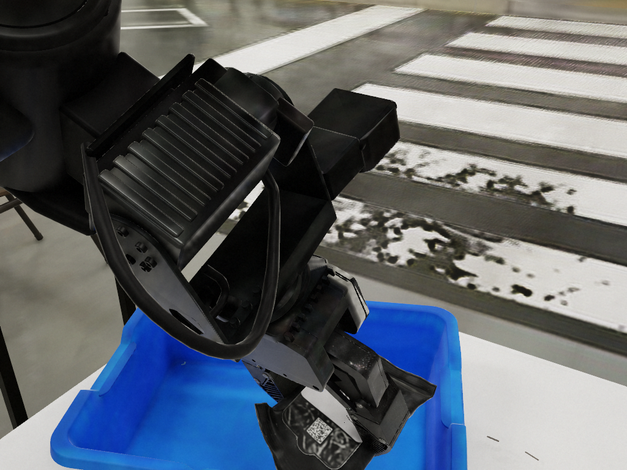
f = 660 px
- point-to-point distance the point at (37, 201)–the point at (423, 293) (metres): 1.93
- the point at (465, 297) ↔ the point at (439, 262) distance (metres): 0.23
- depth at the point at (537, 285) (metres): 2.21
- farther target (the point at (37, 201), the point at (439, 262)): point at (439, 262)
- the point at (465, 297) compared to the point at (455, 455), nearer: point at (455, 455)
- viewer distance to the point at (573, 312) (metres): 2.07
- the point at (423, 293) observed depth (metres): 2.18
